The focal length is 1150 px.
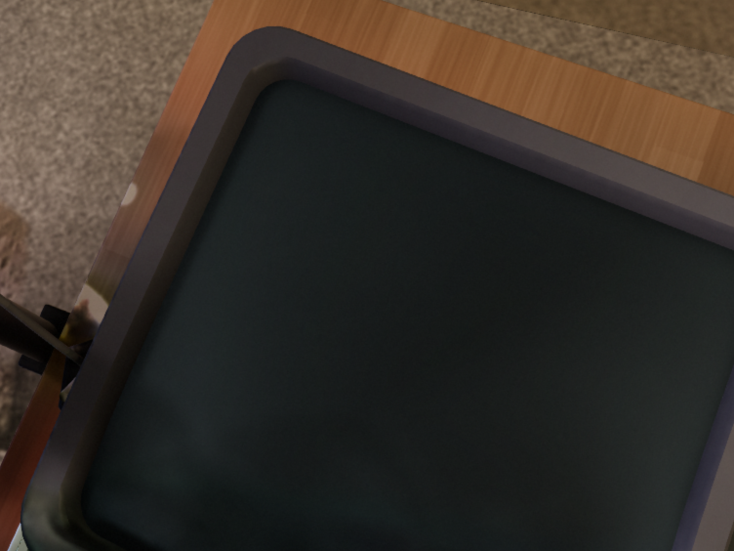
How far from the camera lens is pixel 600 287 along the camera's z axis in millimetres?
633

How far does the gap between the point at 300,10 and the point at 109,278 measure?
10.67 inches

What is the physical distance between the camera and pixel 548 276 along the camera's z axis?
0.64 metres

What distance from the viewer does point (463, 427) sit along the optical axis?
621 millimetres

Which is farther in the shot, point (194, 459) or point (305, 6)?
point (305, 6)

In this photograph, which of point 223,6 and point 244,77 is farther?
point 223,6

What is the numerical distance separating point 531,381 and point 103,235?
1133 mm

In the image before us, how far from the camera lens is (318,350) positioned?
2.088 ft

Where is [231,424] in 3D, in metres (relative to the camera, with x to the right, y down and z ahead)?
(-0.074, 0.081, 0.630)

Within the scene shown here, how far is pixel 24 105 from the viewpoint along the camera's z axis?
170.3 centimetres

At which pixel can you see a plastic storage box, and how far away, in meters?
(365, 383), 0.630 meters

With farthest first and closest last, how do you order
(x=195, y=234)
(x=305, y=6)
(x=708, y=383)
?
(x=305, y=6) → (x=195, y=234) → (x=708, y=383)

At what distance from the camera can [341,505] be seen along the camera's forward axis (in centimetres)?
61.6

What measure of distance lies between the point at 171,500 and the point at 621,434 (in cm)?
24.2

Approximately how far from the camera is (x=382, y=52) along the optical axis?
0.93m

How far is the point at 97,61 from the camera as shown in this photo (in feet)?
5.63

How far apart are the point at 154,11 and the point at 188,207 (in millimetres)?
1162

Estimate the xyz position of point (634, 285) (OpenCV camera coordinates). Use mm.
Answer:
(145, 5, 632)
